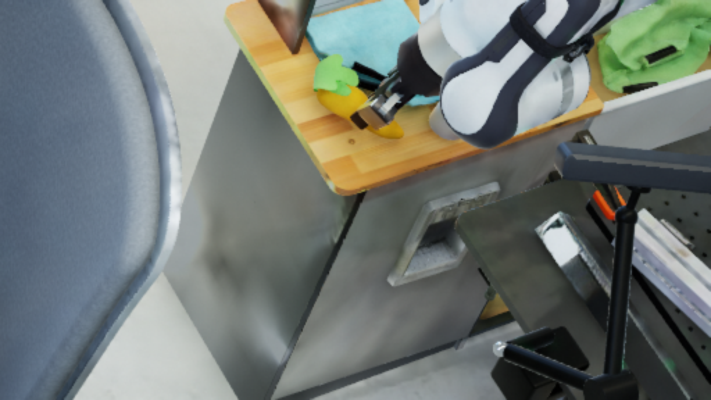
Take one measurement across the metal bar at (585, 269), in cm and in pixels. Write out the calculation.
Real size ≈ 4.5 cm
Edge pixels: (569, 281), (601, 259)
Size in the image = √((601 − 569)² + (281 − 259)²) = 39 px
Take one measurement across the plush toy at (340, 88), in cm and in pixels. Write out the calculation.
Real size ≈ 5.4 cm
Edge pixels: (323, 106), (356, 73)
Size in the image = √((356 − 323)² + (106 − 73)²) = 47 px
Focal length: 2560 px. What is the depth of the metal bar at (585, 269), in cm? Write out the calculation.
Depth = focal length × real size / size in the image = 2560 × 4.5 / 39 = 295.4 cm
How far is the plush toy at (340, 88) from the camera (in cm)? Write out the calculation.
Depth = focal length × real size / size in the image = 2560 × 5.4 / 47 = 294.1 cm
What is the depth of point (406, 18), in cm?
313.8
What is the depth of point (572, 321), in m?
2.774
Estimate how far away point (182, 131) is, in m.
3.702
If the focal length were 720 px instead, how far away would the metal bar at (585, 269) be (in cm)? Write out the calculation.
Depth = focal length × real size / size in the image = 720 × 4.5 / 39 = 83.1 cm
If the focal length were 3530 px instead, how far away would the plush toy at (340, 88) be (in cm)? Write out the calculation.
Depth = focal length × real size / size in the image = 3530 × 5.4 / 47 = 405.6 cm
